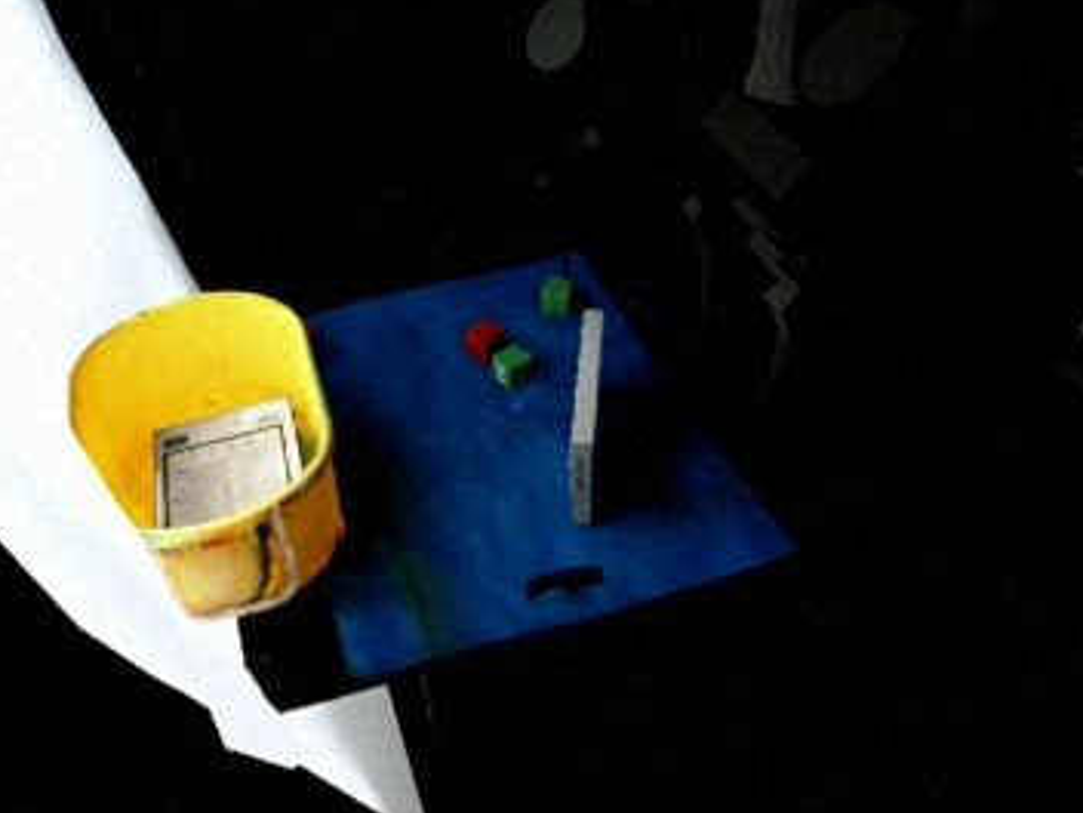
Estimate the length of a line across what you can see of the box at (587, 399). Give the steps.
Actual span ≈ 19.7 cm
Edges: (578, 523), (594, 311)
Span in the image = √((594 − 578)² + (523 − 311)²) = 213 px
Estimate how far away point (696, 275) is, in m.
1.304
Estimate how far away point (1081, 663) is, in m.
0.922
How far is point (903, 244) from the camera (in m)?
1.437
